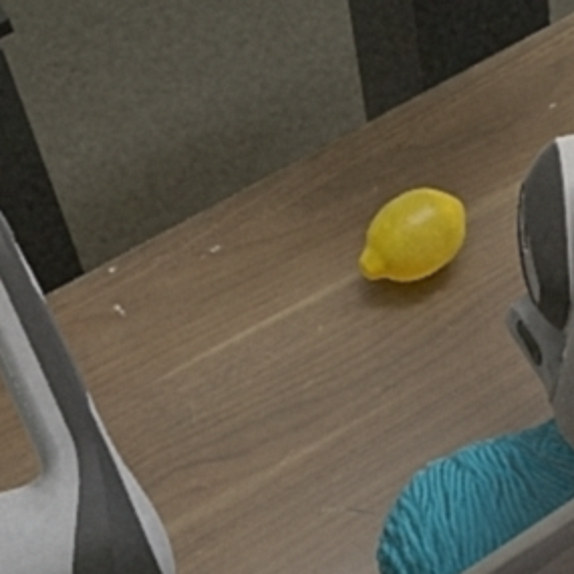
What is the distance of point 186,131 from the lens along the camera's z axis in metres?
2.940

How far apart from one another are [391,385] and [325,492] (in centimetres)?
9.5

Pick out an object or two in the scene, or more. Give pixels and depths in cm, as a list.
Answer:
- toy lemon (411, 222): 173.5 cm

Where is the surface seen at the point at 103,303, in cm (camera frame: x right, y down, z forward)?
(-13.4, 1.2, 180.0)

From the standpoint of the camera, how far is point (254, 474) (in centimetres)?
171.3

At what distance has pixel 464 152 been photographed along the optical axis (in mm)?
1832

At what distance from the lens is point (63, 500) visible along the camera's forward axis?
4.139 feet

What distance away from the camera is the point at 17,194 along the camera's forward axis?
2.084 m

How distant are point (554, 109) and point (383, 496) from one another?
0.343 metres

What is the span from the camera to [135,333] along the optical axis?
5.852 ft

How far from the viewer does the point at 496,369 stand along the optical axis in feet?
5.685

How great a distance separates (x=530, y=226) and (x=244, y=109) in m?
1.558

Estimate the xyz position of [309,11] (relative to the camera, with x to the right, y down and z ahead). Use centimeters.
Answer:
(2.7, -33.7, 301.2)

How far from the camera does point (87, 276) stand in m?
1.814

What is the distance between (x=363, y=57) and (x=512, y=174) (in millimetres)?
632
